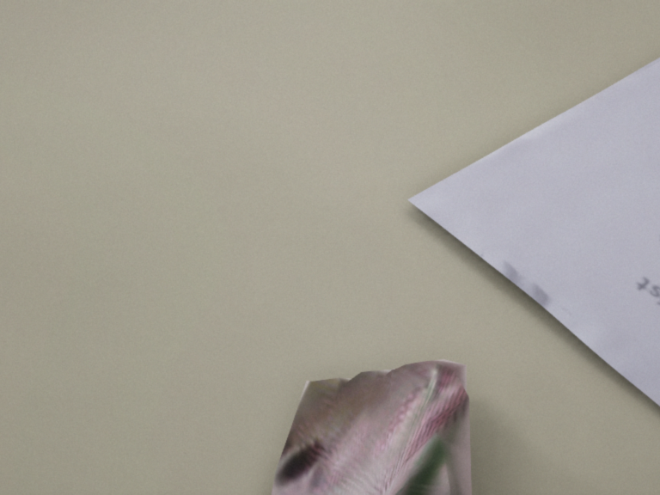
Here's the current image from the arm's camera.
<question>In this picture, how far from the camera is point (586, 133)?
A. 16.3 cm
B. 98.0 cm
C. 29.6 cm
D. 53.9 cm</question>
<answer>C. 29.6 cm</answer>
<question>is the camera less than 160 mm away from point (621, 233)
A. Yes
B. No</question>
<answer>B. No</answer>
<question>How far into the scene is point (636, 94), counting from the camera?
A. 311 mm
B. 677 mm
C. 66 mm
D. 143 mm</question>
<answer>A. 311 mm</answer>
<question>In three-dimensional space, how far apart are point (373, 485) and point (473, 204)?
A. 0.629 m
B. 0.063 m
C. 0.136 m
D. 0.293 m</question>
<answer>C. 0.136 m</answer>
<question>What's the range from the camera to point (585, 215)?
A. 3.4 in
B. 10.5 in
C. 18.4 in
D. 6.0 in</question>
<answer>B. 10.5 in</answer>
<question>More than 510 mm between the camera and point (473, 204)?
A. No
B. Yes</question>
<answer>A. No</answer>
